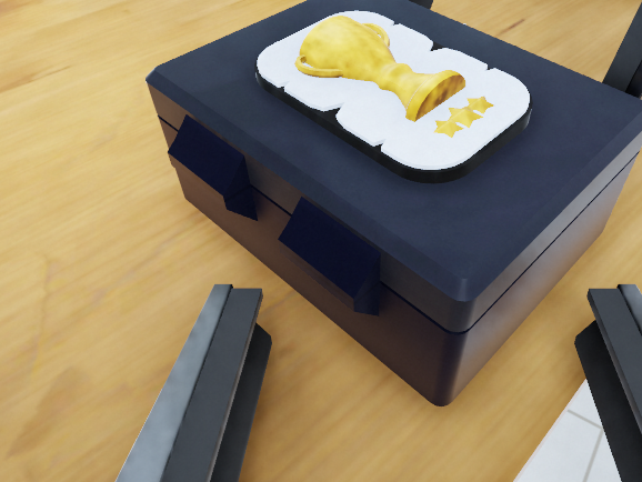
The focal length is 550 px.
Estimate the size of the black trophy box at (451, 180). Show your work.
Physical span ≈ 12.3 cm
Edge pixels: (259, 21), (565, 275)
Apparent span = sqrt((565 - 259)^2 + (275 - 21)^2) = 398 px
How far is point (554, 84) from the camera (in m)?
0.158
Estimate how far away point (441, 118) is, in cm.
13.9
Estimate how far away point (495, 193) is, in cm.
12.8
